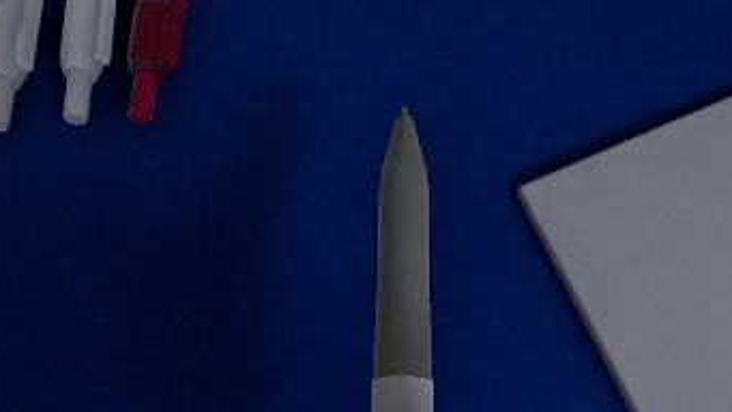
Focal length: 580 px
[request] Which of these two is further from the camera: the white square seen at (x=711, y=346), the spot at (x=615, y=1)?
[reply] spot at (x=615, y=1)
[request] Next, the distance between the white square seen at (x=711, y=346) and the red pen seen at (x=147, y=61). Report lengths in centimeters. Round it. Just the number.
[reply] 15
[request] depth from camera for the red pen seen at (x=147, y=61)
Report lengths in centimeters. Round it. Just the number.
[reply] 15
